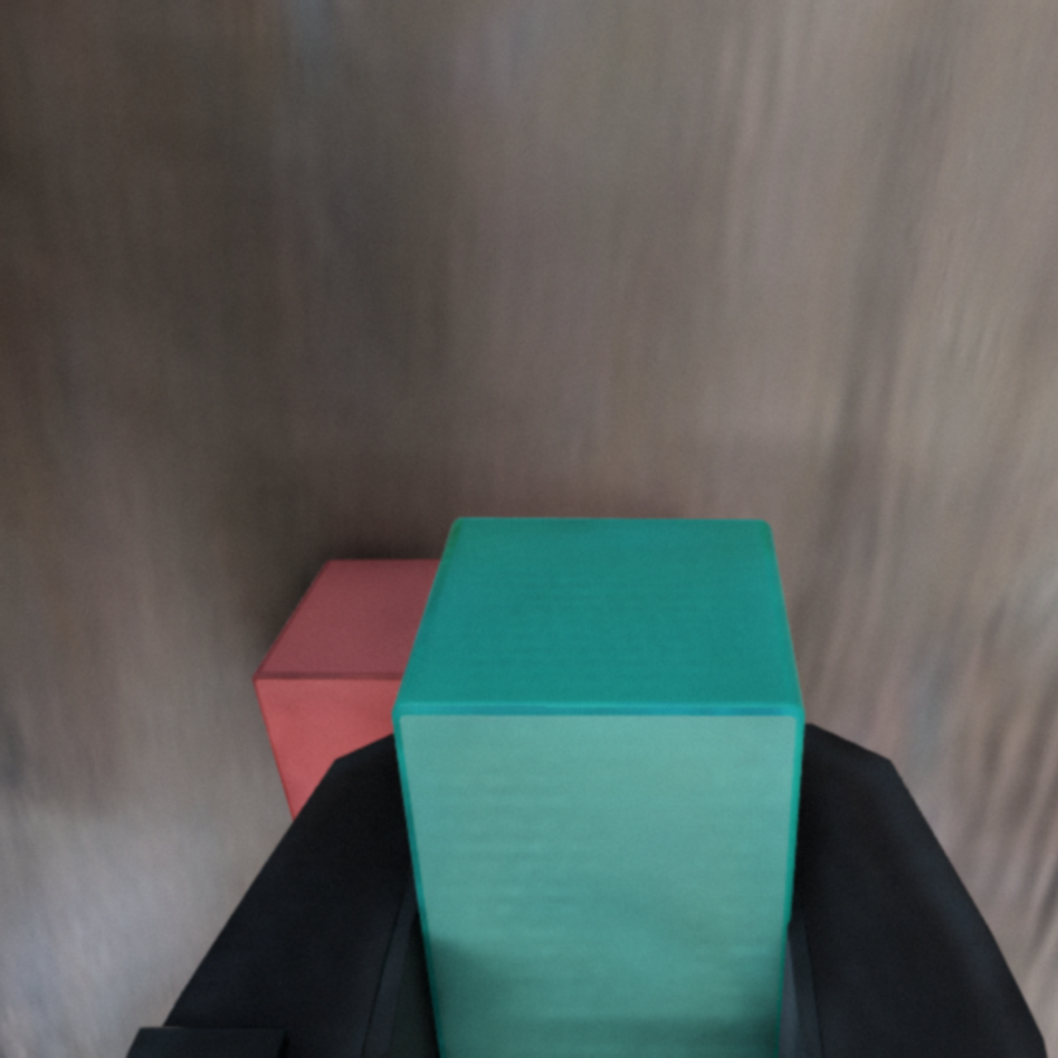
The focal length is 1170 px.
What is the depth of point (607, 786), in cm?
8.5
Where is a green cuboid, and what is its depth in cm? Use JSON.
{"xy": [587, 809], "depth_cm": 8.6}
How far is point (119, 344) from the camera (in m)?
0.159
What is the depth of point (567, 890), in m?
0.090
